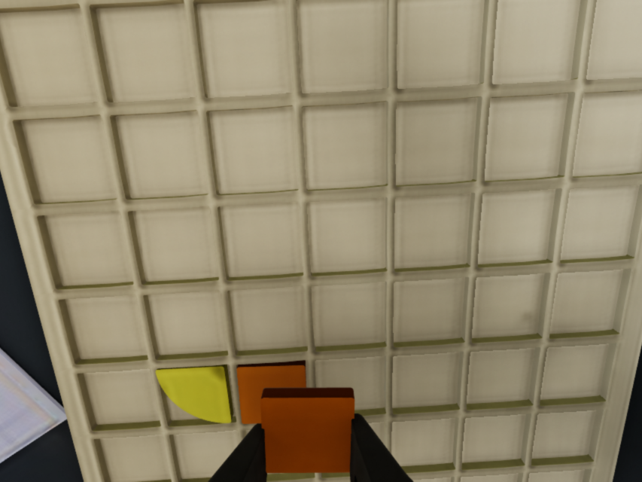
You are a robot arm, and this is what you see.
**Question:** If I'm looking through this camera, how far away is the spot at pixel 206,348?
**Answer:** The spot at pixel 206,348 sits about 13.3 centimeters away.

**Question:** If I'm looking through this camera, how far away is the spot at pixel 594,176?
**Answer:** The spot at pixel 594,176 sits about 11.4 centimeters away.

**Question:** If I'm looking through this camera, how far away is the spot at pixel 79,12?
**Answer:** The spot at pixel 79,12 sits about 10.4 centimeters away.

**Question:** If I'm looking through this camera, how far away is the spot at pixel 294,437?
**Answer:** The spot at pixel 294,437 sits about 9.7 centimeters away.

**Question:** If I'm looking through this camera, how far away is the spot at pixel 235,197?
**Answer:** The spot at pixel 235,197 sits about 11.5 centimeters away.

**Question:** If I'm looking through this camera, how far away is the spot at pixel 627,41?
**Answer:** The spot at pixel 627,41 sits about 10.6 centimeters away.

